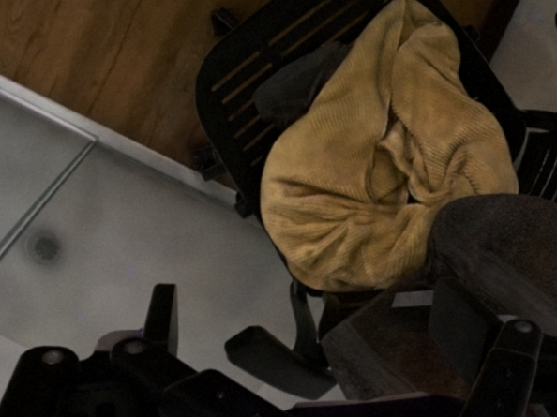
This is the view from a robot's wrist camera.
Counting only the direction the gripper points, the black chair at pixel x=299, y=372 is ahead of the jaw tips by thirty-three centimetres.
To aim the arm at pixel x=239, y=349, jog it one centimetre left and nineteen centimetres down.
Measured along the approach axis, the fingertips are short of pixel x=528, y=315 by twenty-five centimetres.
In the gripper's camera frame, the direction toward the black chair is down.
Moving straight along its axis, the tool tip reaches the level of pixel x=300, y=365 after thirty-two centimetres.
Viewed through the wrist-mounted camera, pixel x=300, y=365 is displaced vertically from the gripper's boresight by twenty-five centimetres down.
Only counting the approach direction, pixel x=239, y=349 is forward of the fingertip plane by twenty-seven centimetres.
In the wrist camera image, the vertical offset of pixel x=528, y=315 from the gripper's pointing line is seventeen centimetres down.
